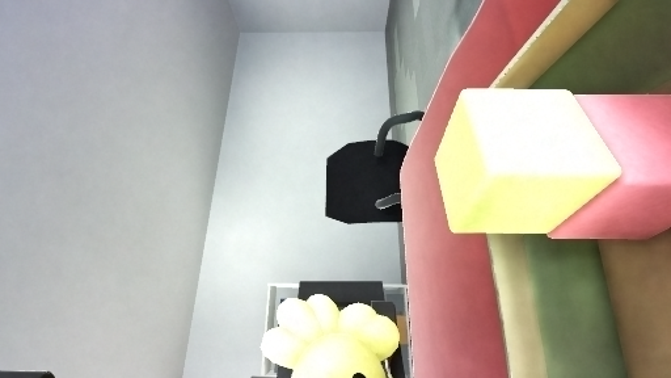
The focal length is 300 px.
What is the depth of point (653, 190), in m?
0.140
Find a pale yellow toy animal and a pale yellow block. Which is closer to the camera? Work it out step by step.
Pale yellow toy animal: pixel (307, 341), depth ≈ 17.6 cm
Pale yellow block: pixel (518, 143), depth ≈ 14.4 cm
Depths: 14.4 < 17.6
Closer to the camera: pale yellow block
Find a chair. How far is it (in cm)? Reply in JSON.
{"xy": [368, 185], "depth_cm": 161.5}
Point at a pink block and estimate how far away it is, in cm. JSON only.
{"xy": [638, 198], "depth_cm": 14.6}
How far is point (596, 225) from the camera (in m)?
0.168
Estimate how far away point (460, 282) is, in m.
0.485
